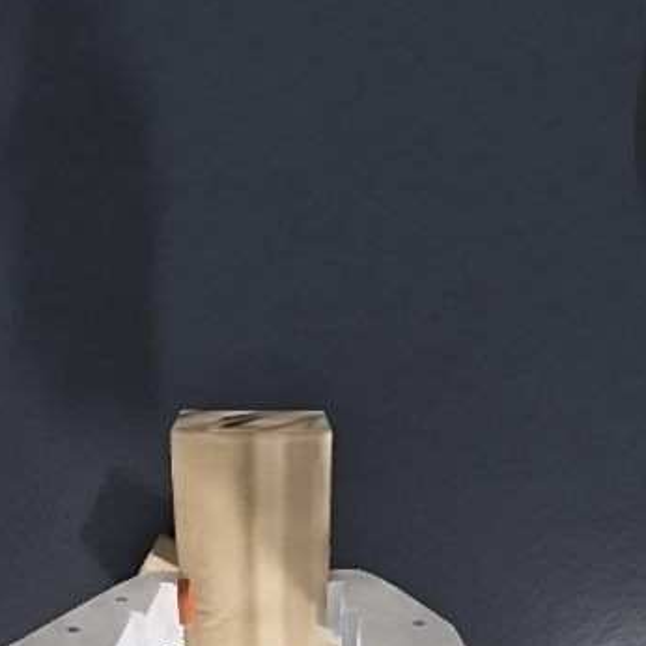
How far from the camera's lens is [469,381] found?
0.124 m

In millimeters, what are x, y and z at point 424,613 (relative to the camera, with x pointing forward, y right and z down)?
(69, 13, 37)

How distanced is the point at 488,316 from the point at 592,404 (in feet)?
0.109

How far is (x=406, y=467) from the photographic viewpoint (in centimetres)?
12.5

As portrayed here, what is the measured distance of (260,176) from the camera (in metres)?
0.118

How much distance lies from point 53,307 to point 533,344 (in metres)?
0.103

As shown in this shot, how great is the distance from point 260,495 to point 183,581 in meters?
0.018

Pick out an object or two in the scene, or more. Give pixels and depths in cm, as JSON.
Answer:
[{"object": "wooden block", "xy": [266, 480], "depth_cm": 7.9}]

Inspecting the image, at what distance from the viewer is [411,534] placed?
0.127 m

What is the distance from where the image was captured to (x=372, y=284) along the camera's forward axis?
12.1 centimetres

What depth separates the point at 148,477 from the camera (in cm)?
12.3

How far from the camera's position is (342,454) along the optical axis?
0.124 meters

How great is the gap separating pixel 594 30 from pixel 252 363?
10.7cm

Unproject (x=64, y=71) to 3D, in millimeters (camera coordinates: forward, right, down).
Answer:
(113, -57, -53)

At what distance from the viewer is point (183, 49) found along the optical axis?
0.114 meters
